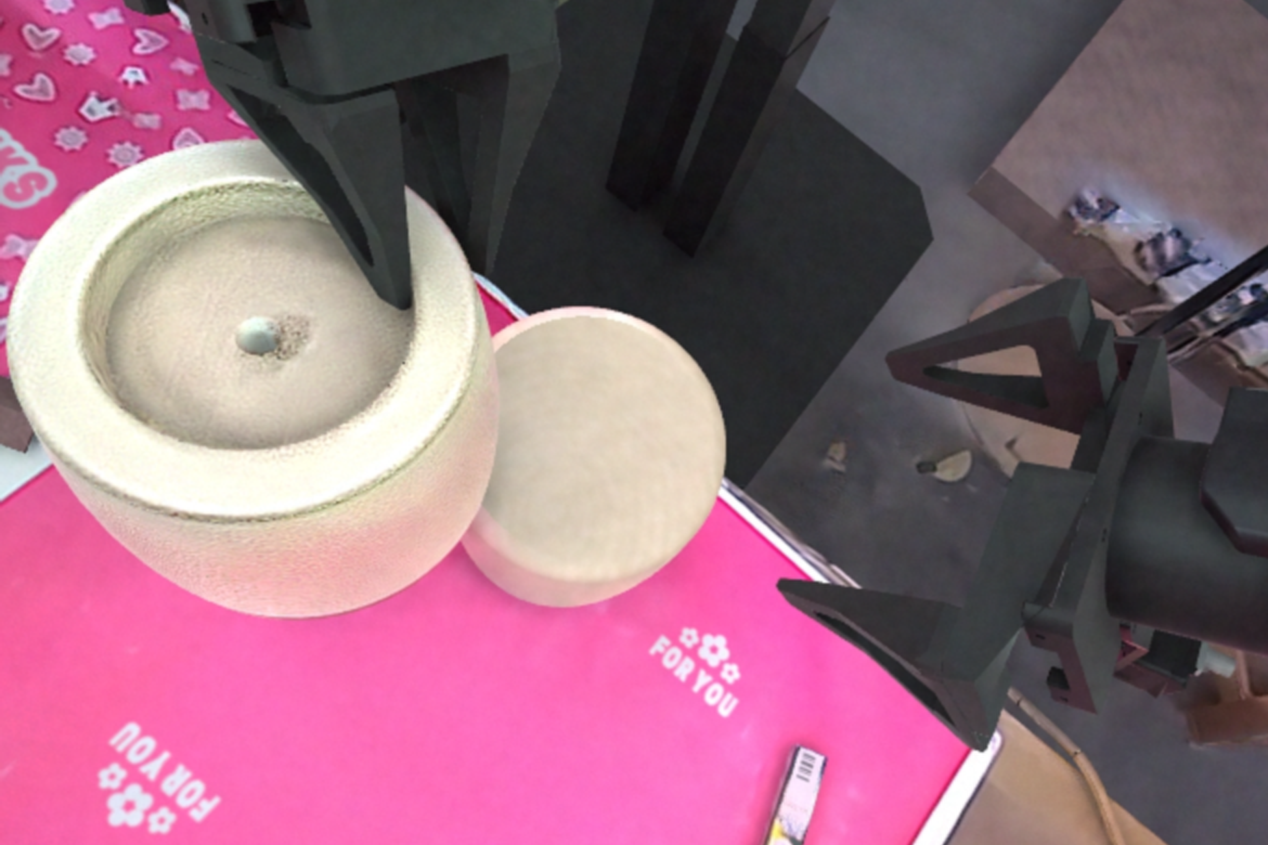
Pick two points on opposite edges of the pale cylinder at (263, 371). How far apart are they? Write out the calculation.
Actual size: about 16.1 cm
Endpoints: (156, 156), (379, 603)
Size in pixels = sqrt((379 - 156)^2 + (603 - 156)^2) = 500 px
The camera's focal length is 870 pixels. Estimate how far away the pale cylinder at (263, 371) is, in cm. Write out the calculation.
Depth = focal length * actual size / size in pixels = 870 * 16.1 / 500 = 28.0 cm
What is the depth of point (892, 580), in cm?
130.4
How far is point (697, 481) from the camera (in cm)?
42.2
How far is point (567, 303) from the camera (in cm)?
104.3
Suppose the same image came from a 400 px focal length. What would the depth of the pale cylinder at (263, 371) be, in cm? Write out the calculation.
Depth = focal length * actual size / size in pixels = 400 * 16.1 / 500 = 12.9 cm
